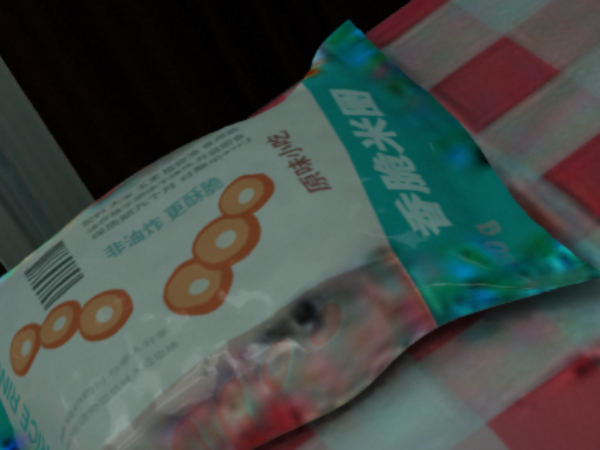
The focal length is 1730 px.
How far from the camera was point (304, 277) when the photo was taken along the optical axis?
0.583 metres

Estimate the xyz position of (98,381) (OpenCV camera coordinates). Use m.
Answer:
(-0.068, 0.053, 0.589)

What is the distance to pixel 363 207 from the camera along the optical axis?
602 mm

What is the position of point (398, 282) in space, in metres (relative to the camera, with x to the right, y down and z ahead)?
(0.033, 0.019, 0.580)

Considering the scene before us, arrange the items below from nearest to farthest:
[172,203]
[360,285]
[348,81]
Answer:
[360,285], [172,203], [348,81]

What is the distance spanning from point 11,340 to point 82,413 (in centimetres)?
5.7

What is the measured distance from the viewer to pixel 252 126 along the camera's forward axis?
2.137ft

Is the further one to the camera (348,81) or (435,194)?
(348,81)

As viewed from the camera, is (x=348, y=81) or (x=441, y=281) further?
(x=348, y=81)

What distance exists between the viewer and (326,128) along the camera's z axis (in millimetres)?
640

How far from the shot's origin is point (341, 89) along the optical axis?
0.670m

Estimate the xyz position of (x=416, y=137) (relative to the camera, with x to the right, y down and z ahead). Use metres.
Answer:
(0.043, -0.033, 0.645)

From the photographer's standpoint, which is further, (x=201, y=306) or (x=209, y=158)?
(x=209, y=158)

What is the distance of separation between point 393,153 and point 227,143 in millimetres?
64

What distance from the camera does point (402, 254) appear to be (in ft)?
1.923

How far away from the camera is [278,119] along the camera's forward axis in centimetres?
65.0

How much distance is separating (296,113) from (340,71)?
4.3cm

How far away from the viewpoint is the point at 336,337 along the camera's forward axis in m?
0.573

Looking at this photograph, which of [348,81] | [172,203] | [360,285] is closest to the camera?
[360,285]

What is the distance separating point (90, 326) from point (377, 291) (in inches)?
4.03

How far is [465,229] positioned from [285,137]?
0.082m

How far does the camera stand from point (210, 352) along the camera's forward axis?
0.578 metres

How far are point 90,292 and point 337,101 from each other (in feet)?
0.406
